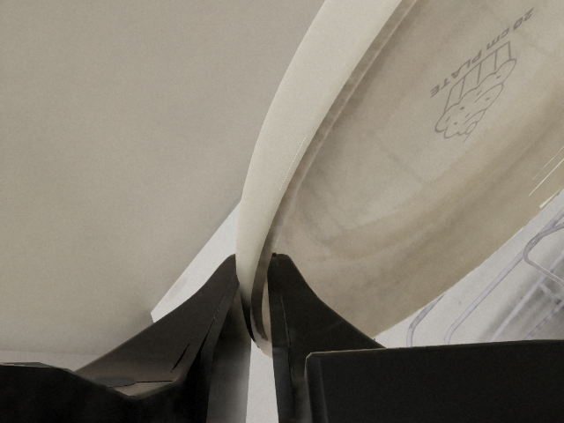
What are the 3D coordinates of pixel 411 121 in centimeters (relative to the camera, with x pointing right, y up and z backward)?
(3.5, 2.5, -15.2)

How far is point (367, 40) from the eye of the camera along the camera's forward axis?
78 mm

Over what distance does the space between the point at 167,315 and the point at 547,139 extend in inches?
7.66

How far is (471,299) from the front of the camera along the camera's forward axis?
388mm

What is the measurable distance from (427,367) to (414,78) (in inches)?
4.50

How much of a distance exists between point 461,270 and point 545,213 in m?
0.16

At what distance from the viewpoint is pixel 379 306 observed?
8.53 inches

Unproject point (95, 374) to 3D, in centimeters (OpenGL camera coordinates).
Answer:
(-2.6, -2.3, -7.8)

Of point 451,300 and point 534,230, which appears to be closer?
point 534,230

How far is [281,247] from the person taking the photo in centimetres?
15.5

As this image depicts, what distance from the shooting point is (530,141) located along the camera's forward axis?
23.1 centimetres

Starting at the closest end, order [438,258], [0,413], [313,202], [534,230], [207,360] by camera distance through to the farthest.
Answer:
[0,413], [207,360], [313,202], [438,258], [534,230]

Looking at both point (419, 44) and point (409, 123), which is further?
point (409, 123)

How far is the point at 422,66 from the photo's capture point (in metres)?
0.14

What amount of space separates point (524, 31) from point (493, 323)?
0.26 metres

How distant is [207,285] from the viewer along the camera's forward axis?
114 millimetres

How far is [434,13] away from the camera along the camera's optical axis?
0.403ft
